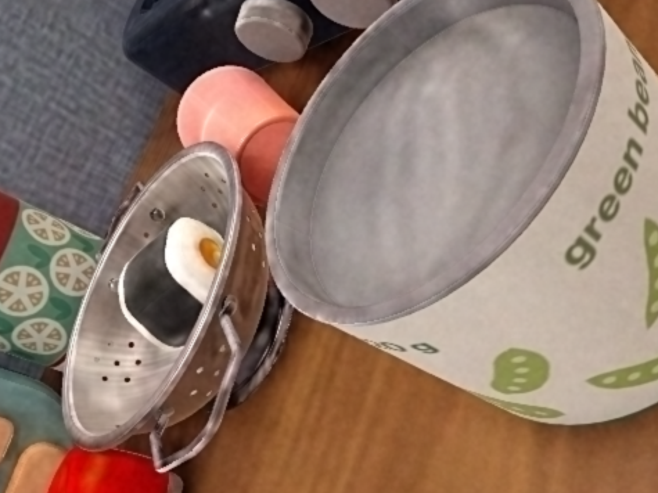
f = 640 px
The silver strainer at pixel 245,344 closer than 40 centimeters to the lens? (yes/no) Yes
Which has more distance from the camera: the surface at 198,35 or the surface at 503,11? The surface at 198,35
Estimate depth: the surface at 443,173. 10 centimeters
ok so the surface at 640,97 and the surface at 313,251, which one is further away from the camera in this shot The surface at 313,251
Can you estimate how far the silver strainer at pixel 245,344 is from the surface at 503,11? 11 centimeters
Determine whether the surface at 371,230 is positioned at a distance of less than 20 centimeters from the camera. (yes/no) Yes
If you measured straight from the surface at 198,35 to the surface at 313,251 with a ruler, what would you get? 20 centimeters
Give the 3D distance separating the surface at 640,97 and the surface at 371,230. 4 centimeters
